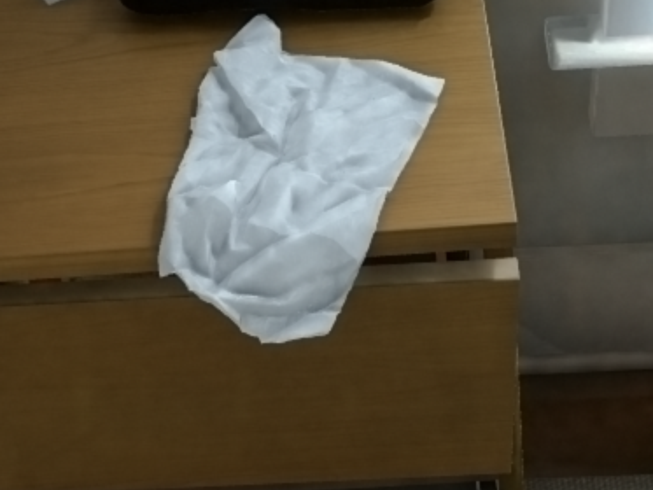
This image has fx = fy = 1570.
distance from the spot at (x=443, y=48) to the flat white paper towel seen at (x=286, y=266) ... 8.0 inches
closer one (the spot at (x=641, y=259), the flat white paper towel seen at (x=286, y=266)) ... The flat white paper towel seen at (x=286, y=266)
the spot at (x=210, y=356) z-depth ... 38.1 inches
the spot at (x=133, y=86) camera depth ... 38.7 inches
the spot at (x=270, y=224) depth value ... 34.7 inches
